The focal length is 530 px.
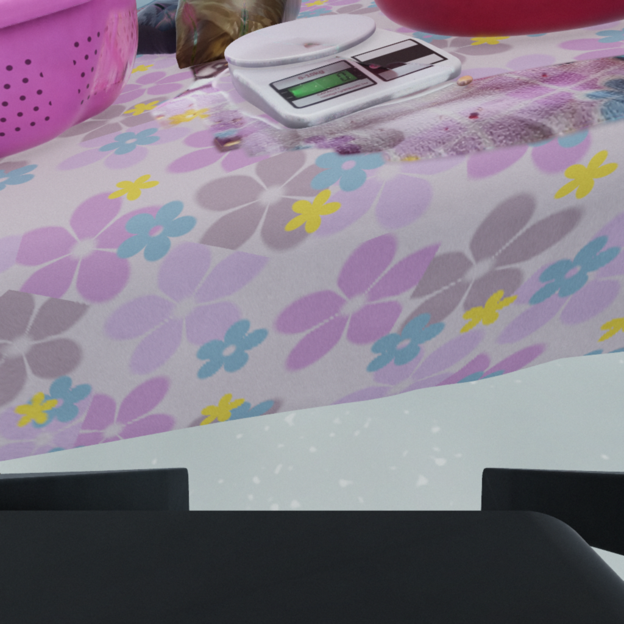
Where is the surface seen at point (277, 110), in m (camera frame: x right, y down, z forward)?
(-0.025, -0.149, 0.394)

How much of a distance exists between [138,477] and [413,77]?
0.39 meters

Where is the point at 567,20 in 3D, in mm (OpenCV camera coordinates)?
(207, -237, 432)

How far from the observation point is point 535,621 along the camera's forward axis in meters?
0.03

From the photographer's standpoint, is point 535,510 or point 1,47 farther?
point 1,47

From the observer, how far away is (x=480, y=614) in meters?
0.03

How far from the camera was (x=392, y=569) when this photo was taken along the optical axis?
0.03m

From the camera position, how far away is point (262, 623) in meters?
0.03

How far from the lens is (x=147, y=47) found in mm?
656

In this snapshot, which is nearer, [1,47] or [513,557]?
[513,557]

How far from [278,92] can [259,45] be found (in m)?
0.12

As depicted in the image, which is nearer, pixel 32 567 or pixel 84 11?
pixel 32 567

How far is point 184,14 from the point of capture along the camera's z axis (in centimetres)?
58.1

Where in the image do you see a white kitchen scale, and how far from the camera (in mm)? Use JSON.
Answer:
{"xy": [368, 64], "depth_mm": 427}

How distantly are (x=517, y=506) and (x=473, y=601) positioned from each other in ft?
0.24

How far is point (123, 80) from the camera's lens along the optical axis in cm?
49.0

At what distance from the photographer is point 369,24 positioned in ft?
1.59
